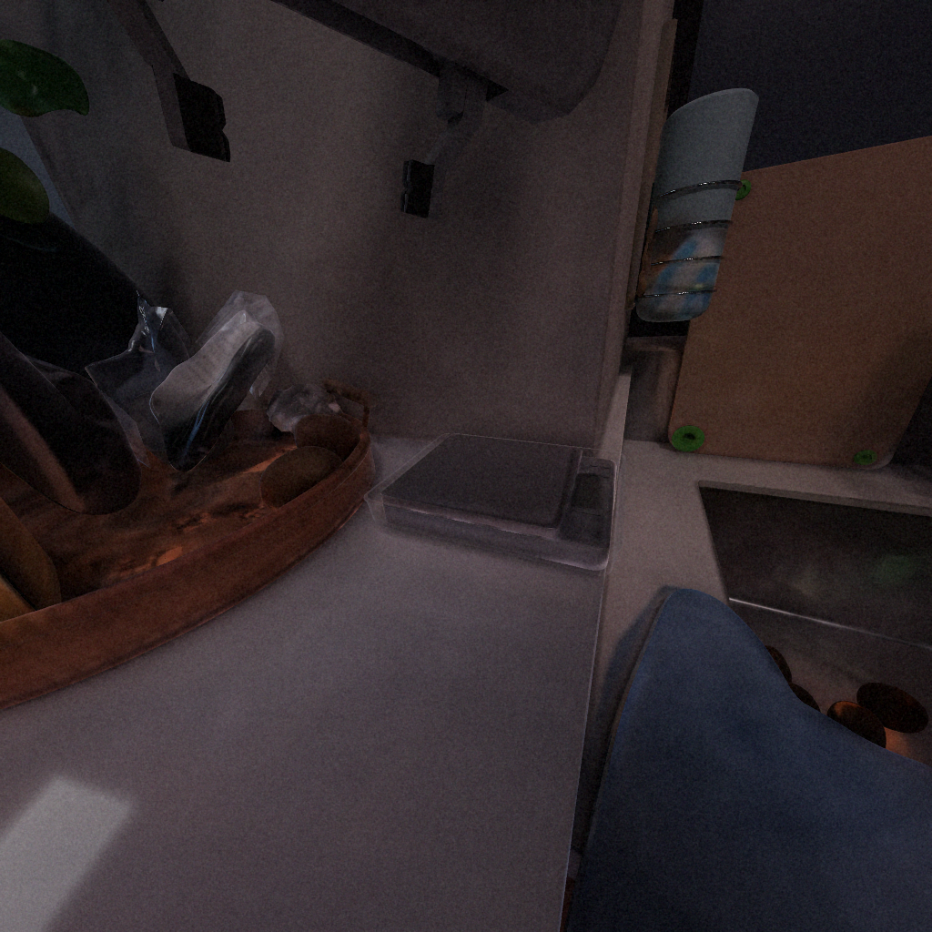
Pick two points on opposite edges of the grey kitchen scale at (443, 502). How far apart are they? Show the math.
True span ≈ 14.6 cm
Opposite edges: (401, 465), (625, 517)
Apparent span = √((625 - 401)² + (517 - 465)²) = 230 px
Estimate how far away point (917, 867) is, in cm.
14.5
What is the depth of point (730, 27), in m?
0.538
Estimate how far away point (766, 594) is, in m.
0.511
